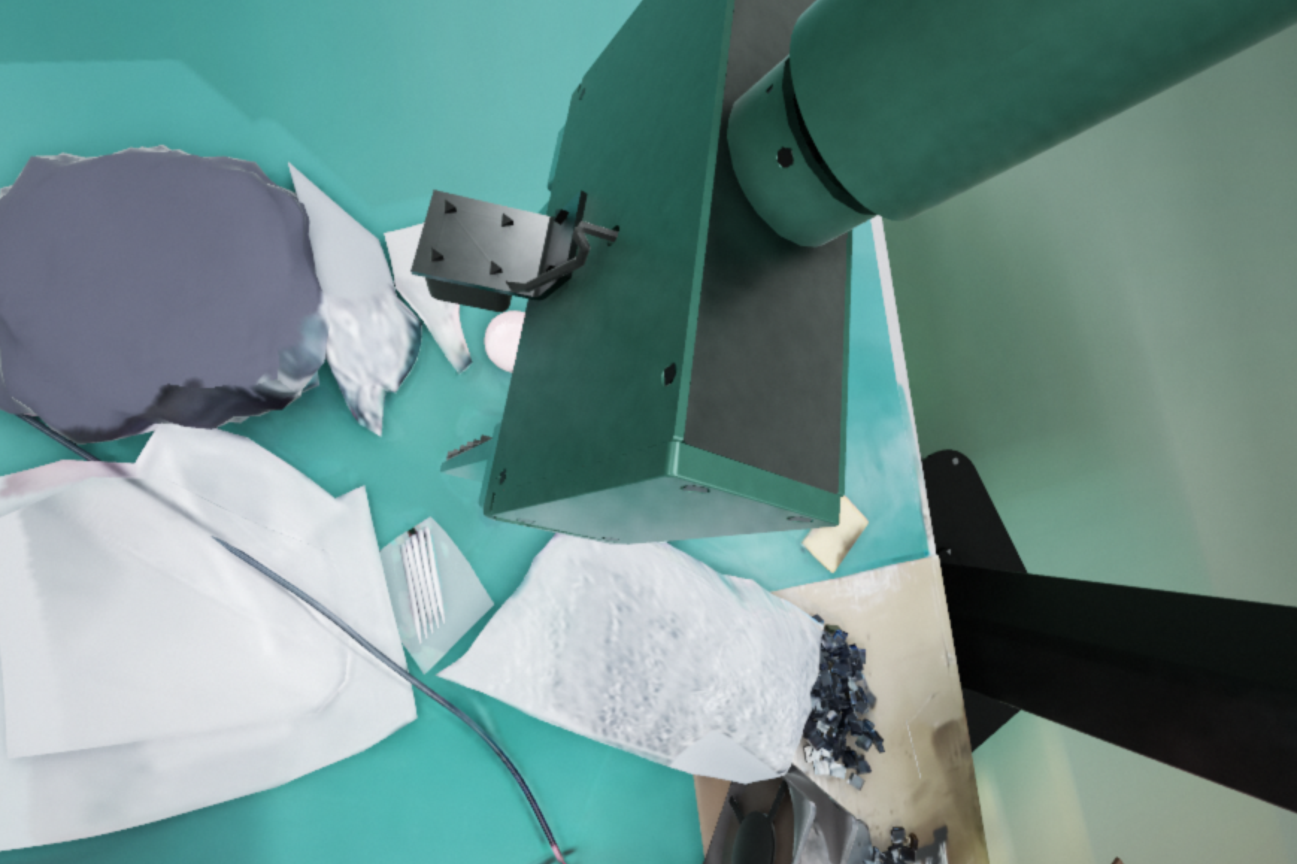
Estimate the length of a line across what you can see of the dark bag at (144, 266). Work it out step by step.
Actual span ≈ 19.1 cm
Edges: (131, 147), (163, 423)
Apparent span = sqrt((163 - 131)^2 + (423 - 147)^2) = 278 px
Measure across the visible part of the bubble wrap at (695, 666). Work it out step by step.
Actual span ≈ 25.2 cm
Edges: (510, 596), (811, 710)
Apparent span = sqrt((811 - 510)^2 + (710 - 596)^2) = 322 px
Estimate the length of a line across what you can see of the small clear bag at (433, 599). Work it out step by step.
Actual span ≈ 9.1 cm
Edges: (392, 541), (460, 638)
Apparent span = sqrt((460 - 392)^2 + (638 - 541)^2) = 118 px
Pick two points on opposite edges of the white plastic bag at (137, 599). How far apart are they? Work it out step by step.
Actual span ≈ 23.8 cm
Edges: (105, 462), (187, 811)
Apparent span = sqrt((187 - 105)^2 + (811 - 462)^2) = 359 px
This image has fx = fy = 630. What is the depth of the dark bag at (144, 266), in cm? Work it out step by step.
Distance = focal length * actual span / apparent span = 630 * 19.1 / 278 = 43.3 cm
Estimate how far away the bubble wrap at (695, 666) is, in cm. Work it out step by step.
Distance = focal length * actual span / apparent span = 630 * 25.2 / 322 = 49.3 cm
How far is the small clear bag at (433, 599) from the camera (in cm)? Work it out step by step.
Distance = focal length * actual span / apparent span = 630 * 9.1 / 118 = 48.6 cm
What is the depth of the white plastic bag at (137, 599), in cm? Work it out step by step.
Distance = focal length * actual span / apparent span = 630 * 23.8 / 359 = 41.8 cm
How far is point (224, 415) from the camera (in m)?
0.44
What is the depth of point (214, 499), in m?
0.44
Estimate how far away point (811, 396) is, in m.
0.13
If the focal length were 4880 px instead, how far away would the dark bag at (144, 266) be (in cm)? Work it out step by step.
Distance = focal length * actual span / apparent span = 4880 * 19.1 / 278 = 335.3 cm
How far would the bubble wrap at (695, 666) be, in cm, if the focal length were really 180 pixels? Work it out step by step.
Distance = focal length * actual span / apparent span = 180 * 25.2 / 322 = 14.1 cm
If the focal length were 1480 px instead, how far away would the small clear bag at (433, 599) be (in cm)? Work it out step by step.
Distance = focal length * actual span / apparent span = 1480 * 9.1 / 118 = 114.1 cm
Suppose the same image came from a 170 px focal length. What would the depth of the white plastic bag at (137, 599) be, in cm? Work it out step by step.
Distance = focal length * actual span / apparent span = 170 * 23.8 / 359 = 11.3 cm
